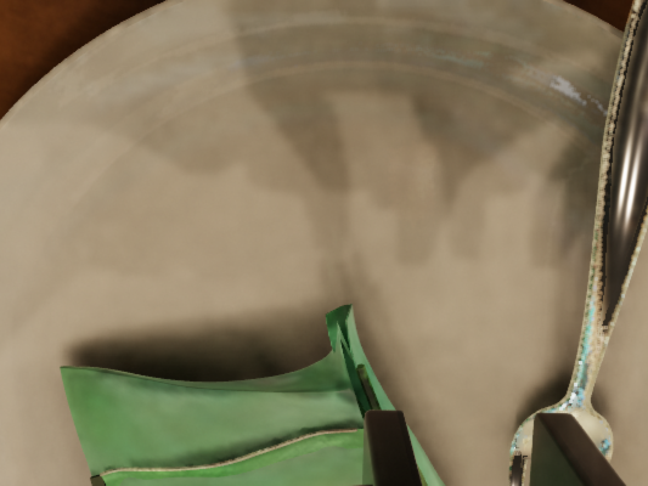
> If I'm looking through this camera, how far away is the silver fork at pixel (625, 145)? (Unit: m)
0.186
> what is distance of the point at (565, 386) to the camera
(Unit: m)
0.242
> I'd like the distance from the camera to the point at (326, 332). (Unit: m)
0.235
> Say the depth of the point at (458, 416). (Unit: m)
0.246
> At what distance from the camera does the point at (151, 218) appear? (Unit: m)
0.220
